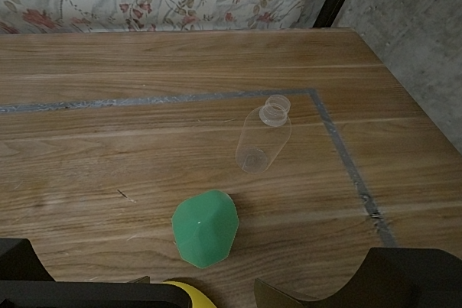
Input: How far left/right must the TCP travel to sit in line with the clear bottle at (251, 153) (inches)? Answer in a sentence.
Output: The left/right displacement of the clear bottle at (251, 153) relative to the tool tip is 2.4 in right.
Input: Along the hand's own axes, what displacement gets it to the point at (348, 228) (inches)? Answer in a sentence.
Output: Measured from the fingertips in the gripper's own frame, the point at (348, 228) lies 8.1 in right, 2.2 in down and 5.0 in forward.
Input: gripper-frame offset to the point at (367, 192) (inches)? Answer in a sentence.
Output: The fingertips will meet the point at (367, 192) after a gripper-frame move of 10.2 in right, 0.7 in down and 6.5 in forward.
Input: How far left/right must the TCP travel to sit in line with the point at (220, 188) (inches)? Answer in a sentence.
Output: The left/right displacement of the point at (220, 188) relative to the tool tip is 0.9 in right.
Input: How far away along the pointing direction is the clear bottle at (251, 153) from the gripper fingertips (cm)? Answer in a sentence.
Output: The clear bottle at (251, 153) lies ahead of the gripper tips, along the gripper axis, by 13.6 cm.
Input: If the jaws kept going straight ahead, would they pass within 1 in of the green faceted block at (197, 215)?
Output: Yes.
